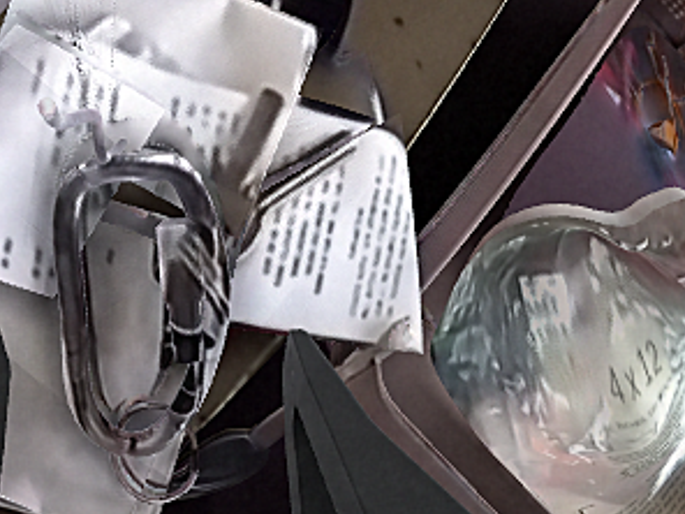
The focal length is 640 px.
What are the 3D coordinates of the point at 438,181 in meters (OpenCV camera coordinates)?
(0.047, -0.035, 0.309)

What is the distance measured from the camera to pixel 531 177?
0.295 meters

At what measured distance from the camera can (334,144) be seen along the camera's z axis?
0.550 ft

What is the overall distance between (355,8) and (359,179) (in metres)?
0.069

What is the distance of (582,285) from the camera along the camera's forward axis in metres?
0.224

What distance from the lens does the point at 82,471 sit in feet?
0.493

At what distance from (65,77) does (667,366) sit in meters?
0.200

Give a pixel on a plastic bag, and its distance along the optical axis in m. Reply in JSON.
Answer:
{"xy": [628, 295], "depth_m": 0.214}

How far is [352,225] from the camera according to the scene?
17.0 cm

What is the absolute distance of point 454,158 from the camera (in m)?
0.313

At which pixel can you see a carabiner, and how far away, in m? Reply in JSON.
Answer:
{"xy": [183, 258], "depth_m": 0.139}

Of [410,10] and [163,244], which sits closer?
[163,244]

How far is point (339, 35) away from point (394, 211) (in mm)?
65

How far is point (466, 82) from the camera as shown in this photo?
1.059ft

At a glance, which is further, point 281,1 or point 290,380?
point 281,1

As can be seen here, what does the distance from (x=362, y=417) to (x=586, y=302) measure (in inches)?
5.86

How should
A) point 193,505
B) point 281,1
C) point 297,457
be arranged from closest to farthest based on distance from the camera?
point 297,457 → point 281,1 → point 193,505

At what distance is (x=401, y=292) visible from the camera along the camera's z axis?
178 millimetres

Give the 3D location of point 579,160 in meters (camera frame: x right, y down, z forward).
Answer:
(0.117, -0.044, 0.300)
